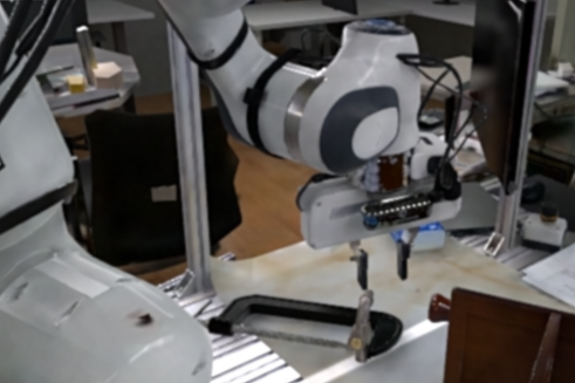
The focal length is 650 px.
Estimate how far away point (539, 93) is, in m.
2.27
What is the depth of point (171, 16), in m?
0.56
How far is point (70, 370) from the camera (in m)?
0.38
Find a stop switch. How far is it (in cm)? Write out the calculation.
Location: (535, 237)
Opposite edges: (540, 250), (551, 201)
Size in pixels = sqrt((551 - 540)**2 + (250 - 201)**2) = 50 px
Actual size ~ 10.2 cm
Depth = focal length * actual size / size in pixels = 650 * 10.2 / 50 = 132.6 cm
